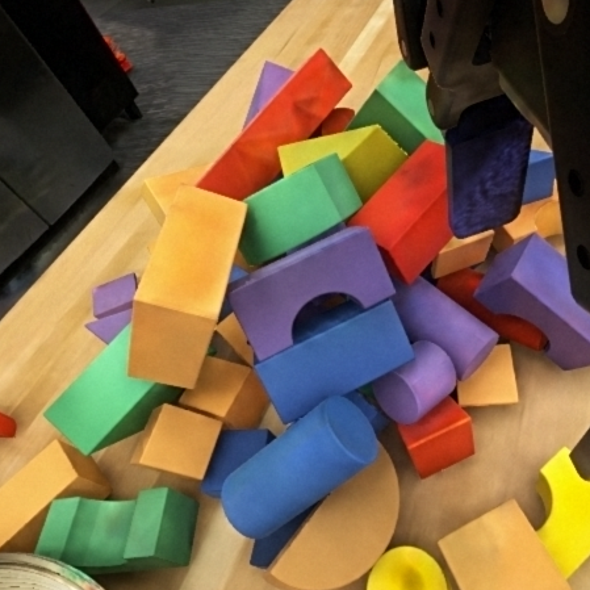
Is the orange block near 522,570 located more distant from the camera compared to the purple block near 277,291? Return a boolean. False
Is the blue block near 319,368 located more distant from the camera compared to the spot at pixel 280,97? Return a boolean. False
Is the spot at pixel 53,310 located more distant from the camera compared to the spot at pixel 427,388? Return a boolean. True
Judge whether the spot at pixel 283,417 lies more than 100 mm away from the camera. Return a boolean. True
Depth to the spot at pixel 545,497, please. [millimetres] 225 mm.
